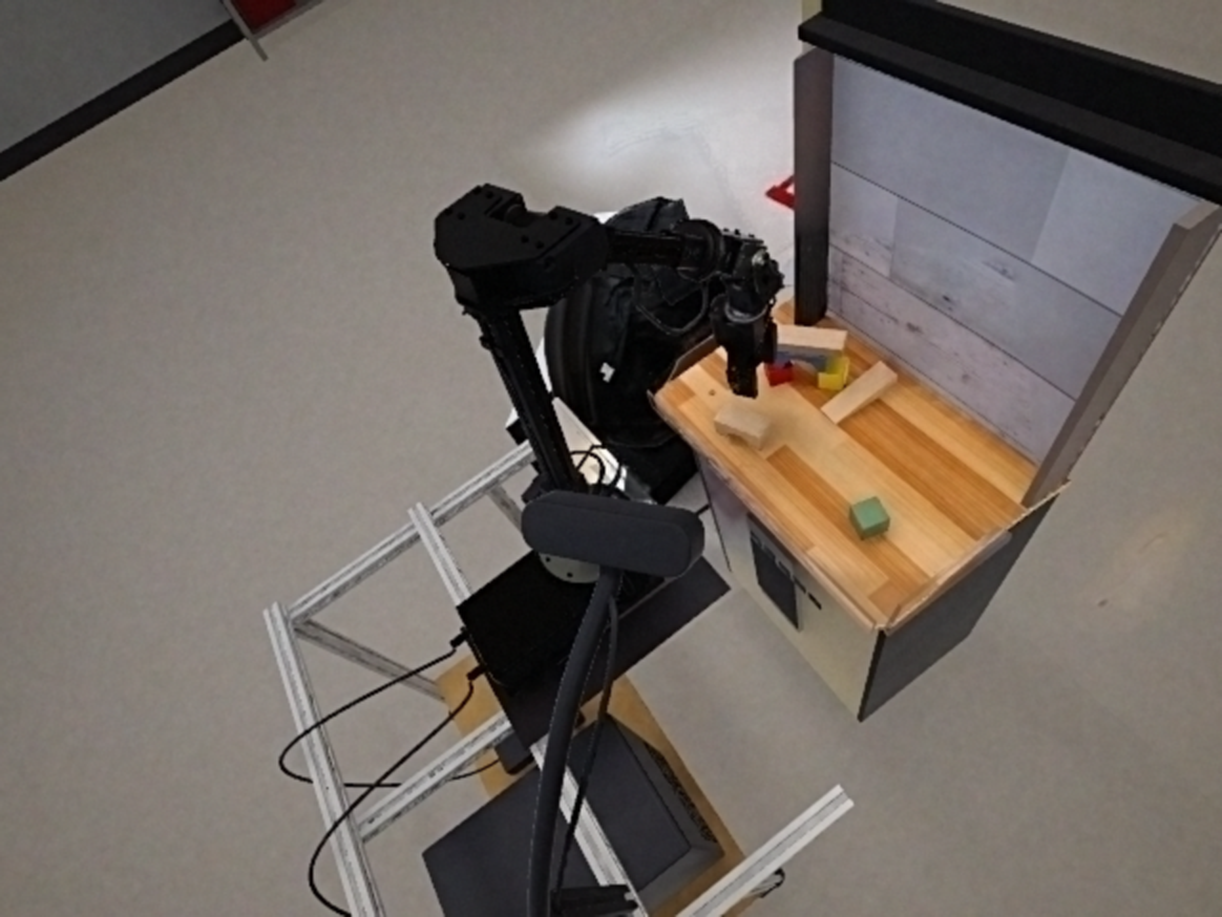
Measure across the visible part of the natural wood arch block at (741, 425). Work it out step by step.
Real size ≈ 6.7 cm
Endpoints: (716, 415), (769, 436)
Size in pixels = √((769 − 716)² + (436 − 415)²) = 57 px
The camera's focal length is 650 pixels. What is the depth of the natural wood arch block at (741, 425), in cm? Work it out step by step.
Depth = focal length × real size / size in pixels = 650 × 6.7 / 57 = 76.4 cm
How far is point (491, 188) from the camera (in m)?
0.407
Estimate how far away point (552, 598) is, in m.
0.620
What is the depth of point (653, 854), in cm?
64.6
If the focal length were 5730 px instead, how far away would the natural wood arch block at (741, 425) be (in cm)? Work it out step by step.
Depth = focal length × real size / size in pixels = 5730 × 6.7 / 57 = 673.5 cm
